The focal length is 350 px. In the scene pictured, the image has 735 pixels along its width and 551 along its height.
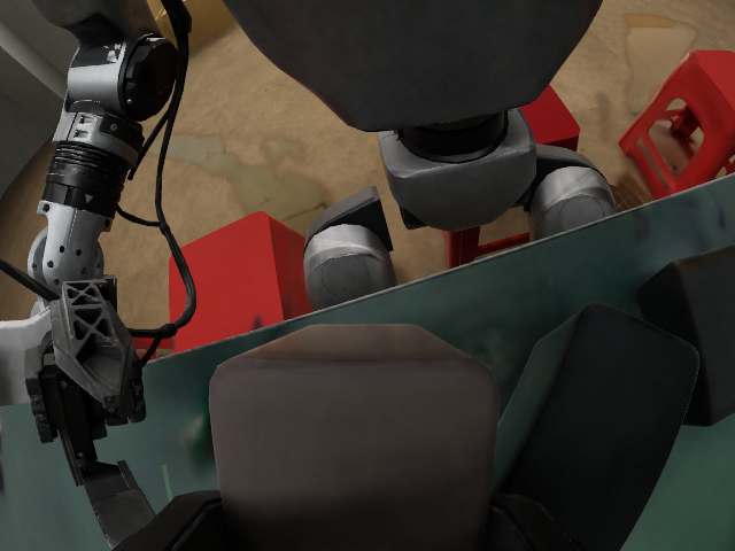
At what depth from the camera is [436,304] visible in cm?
21.3

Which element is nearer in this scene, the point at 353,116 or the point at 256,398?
the point at 256,398

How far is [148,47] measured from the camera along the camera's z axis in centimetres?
15.8

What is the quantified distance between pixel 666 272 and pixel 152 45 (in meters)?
0.33

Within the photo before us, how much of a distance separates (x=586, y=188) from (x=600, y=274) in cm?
12.1

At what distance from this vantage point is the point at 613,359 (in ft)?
0.32

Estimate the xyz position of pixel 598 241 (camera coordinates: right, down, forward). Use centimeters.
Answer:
(15.1, -2.2, 19.5)

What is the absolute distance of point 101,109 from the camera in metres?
0.16

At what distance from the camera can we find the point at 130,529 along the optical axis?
101 mm

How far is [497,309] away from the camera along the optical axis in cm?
20.2

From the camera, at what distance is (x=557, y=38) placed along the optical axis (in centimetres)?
12.8

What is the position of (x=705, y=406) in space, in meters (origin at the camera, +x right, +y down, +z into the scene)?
(0.162, 0.063, 0.105)

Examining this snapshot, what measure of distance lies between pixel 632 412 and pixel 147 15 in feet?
1.06

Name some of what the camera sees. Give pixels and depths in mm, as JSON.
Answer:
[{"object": "red stool", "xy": [716, 90], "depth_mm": 457}]

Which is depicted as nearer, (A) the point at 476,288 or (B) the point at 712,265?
(B) the point at 712,265

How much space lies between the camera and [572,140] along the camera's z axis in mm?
515

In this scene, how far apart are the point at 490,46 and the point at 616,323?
12.8 cm

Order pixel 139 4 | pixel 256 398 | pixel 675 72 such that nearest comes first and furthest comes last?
pixel 256 398, pixel 139 4, pixel 675 72
